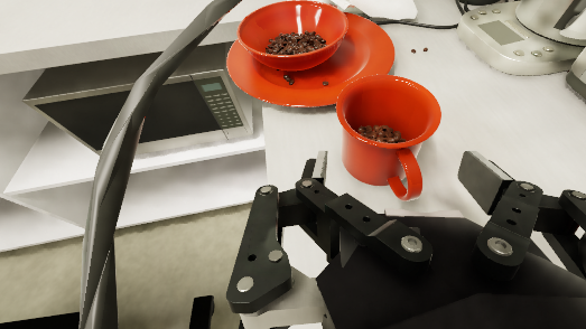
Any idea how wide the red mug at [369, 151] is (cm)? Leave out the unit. 7.4
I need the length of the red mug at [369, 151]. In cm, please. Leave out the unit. 11.0
